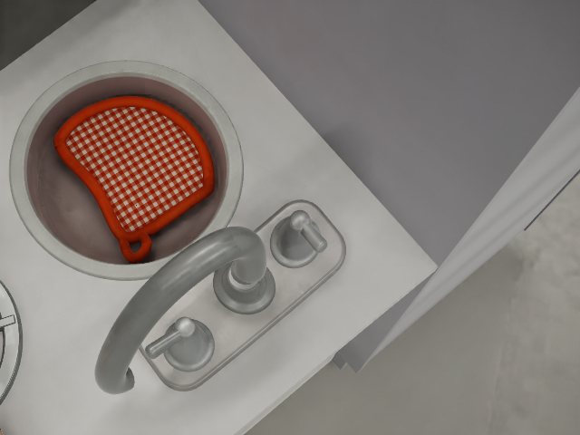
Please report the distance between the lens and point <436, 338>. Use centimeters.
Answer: 124
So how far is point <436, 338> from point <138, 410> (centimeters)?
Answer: 56
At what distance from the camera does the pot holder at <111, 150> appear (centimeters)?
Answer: 82
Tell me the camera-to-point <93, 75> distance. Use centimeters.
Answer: 81
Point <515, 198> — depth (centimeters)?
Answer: 79
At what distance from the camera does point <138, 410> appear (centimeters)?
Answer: 74
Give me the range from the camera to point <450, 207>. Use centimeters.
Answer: 71
